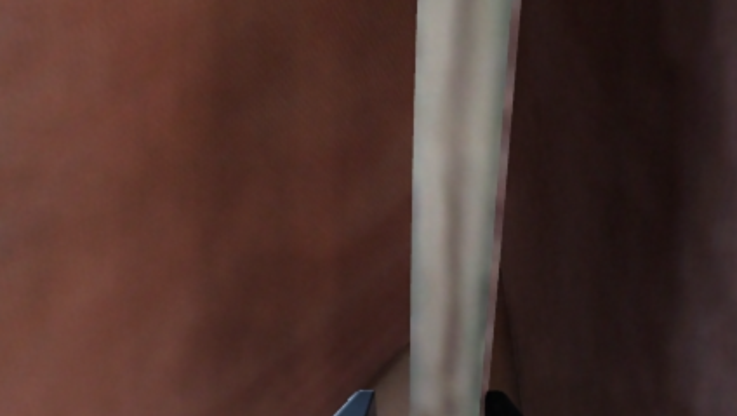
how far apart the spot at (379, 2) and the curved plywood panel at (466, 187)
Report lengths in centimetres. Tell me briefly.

~16.1 cm

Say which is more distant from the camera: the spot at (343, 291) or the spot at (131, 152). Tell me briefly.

Farther: the spot at (343, 291)

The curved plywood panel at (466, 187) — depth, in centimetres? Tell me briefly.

Close to 6.3 cm.

